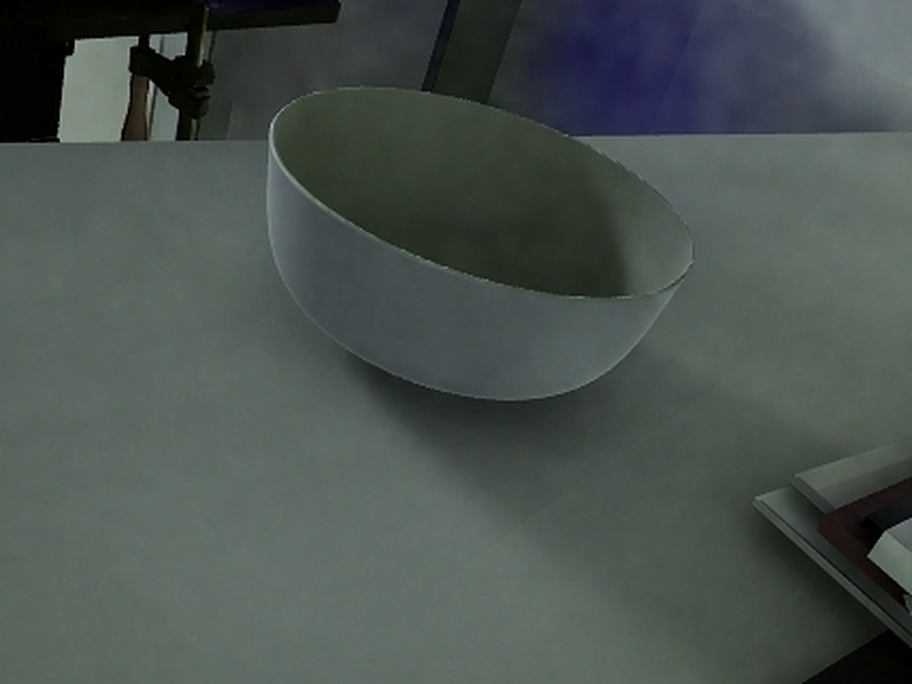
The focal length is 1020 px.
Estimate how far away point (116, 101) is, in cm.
156.6
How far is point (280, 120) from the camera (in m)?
0.395
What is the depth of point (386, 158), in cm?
46.9
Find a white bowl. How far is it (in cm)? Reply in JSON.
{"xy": [482, 214], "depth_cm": 48.3}
